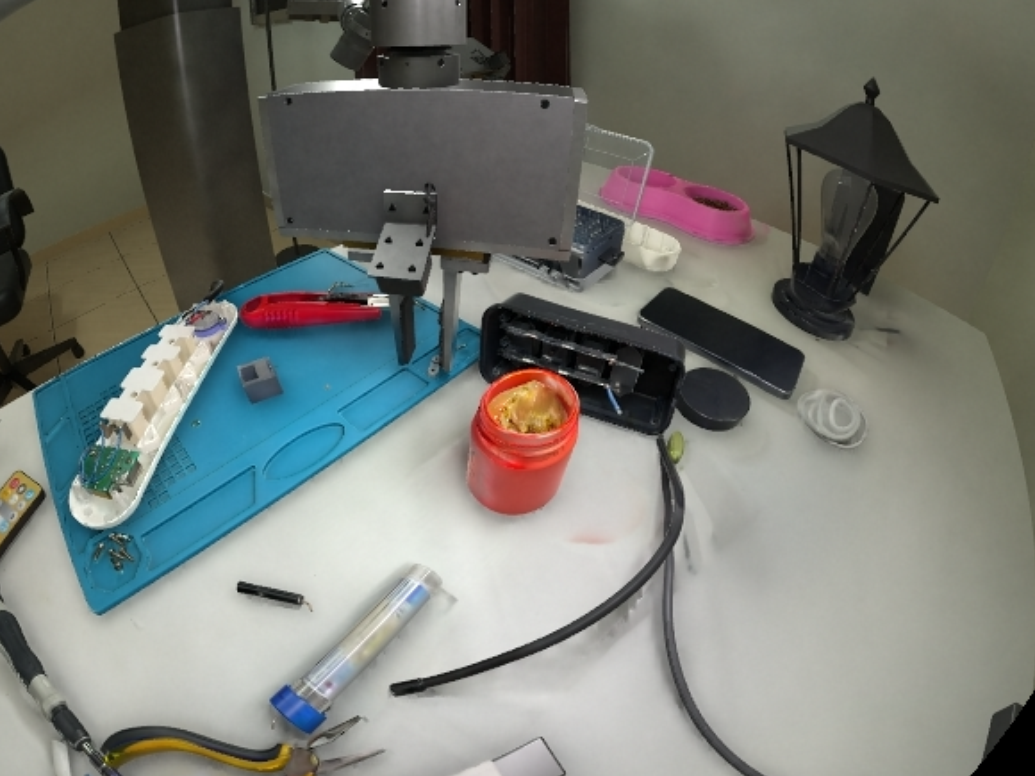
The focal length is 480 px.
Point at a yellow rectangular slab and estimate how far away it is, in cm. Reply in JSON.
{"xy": [9, 512], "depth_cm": 19.9}
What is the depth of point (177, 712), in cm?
13.9
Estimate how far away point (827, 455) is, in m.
0.253
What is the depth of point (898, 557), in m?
0.177
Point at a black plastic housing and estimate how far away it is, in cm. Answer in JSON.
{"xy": [625, 375], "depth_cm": 29.3}
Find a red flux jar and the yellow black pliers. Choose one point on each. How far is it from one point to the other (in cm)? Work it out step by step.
Red flux jar: at (525, 475), depth ≈ 21.4 cm
Yellow black pliers: at (298, 762), depth ≈ 12.4 cm
Difference in the image plane ≈ 13.9 cm
Depth difference = 21.4 - 12.4 = 9.0 cm
Distance = √(difference in the image plane² + depth difference²) = √(13.9² + 9.0²) = 16.6 cm
